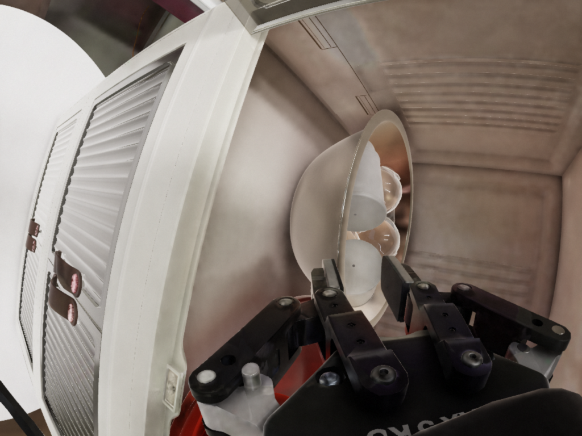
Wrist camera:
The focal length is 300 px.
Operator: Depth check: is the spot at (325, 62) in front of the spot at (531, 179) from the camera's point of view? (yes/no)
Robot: yes
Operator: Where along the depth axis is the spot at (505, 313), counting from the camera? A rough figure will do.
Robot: 9 centimetres
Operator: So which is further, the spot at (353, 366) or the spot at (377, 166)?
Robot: the spot at (377, 166)
